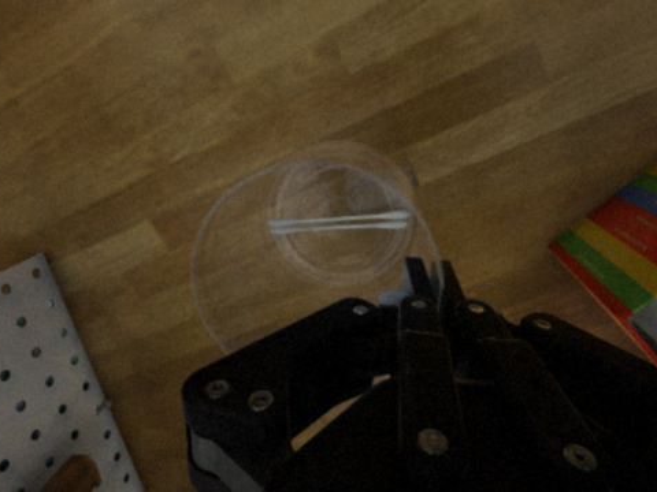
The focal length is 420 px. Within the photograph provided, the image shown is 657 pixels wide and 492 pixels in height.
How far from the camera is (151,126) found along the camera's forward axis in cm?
27.9

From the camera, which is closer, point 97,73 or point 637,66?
point 637,66

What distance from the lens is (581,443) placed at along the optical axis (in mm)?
73

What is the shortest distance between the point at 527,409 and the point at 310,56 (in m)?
0.23

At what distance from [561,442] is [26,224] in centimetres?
36.2

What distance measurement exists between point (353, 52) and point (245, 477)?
23.1 centimetres

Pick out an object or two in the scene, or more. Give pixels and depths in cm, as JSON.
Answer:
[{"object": "thin white stick", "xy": [284, 222], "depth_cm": 23.4}]

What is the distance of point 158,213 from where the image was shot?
0.988 ft

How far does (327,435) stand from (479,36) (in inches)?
9.24

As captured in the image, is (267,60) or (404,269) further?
(267,60)

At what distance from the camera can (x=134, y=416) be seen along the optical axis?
0.38 meters

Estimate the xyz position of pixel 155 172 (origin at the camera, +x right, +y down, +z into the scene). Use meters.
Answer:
(-0.116, -0.049, 0.290)

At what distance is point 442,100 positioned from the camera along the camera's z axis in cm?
24.8

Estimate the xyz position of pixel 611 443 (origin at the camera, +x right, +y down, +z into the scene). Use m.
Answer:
(0.057, 0.040, 0.081)

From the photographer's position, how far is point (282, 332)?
10.9cm

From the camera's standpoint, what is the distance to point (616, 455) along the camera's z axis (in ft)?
0.26

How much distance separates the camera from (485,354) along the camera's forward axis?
0.330ft

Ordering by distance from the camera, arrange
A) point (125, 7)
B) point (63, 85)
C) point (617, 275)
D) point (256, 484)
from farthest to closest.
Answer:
point (63, 85) → point (125, 7) → point (617, 275) → point (256, 484)
